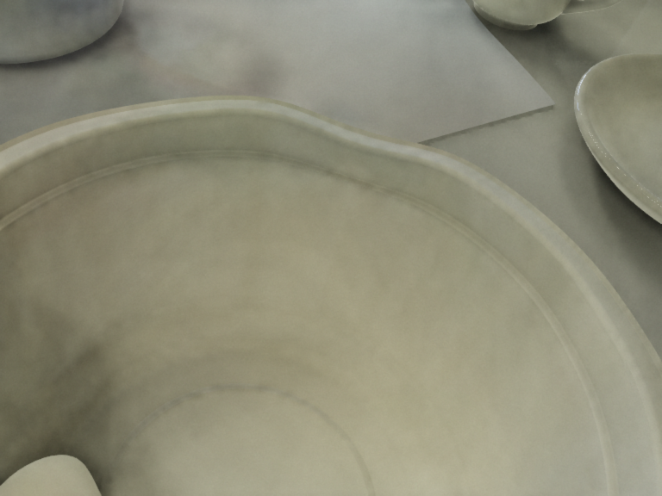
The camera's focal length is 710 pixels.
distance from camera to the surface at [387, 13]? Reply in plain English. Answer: The range from the camera to the surface at [387, 13] is 12.9 inches.
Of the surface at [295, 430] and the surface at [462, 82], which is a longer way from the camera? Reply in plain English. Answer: In terms of distance to the camera, between the surface at [295, 430] and the surface at [462, 82] the larger belongs to the surface at [462, 82].
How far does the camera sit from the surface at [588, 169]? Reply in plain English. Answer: The depth of the surface at [588, 169] is 10.8 inches.
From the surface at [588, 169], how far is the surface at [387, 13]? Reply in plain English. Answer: The surface at [387, 13] lies at a distance from the surface at [588, 169] of about 4.7 inches.
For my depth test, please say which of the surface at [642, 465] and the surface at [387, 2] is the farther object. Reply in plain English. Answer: Between the surface at [642, 465] and the surface at [387, 2], the greater distance from the camera belongs to the surface at [387, 2].
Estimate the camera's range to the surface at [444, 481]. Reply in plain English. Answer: From the look of it, the surface at [444, 481] is 6.7 inches from the camera.
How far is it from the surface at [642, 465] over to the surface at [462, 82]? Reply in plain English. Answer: The distance of the surface at [642, 465] from the surface at [462, 82] is about 8.0 inches.
